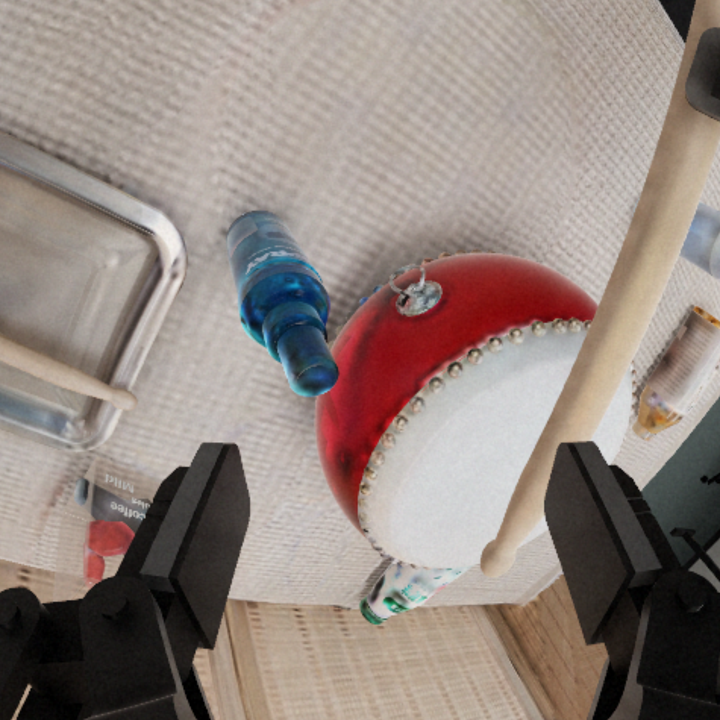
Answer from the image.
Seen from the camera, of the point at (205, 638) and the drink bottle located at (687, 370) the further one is the drink bottle located at (687, 370).
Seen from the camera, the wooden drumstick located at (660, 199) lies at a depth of 10.0 cm.
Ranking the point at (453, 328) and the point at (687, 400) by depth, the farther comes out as the point at (687, 400).
